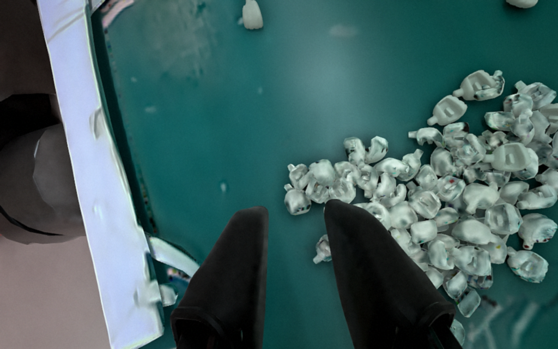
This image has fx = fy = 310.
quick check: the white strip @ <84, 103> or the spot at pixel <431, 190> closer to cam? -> the spot at pixel <431, 190>
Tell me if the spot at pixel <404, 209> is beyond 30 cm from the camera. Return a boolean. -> false
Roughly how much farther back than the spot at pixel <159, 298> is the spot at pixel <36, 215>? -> around 7.7 cm
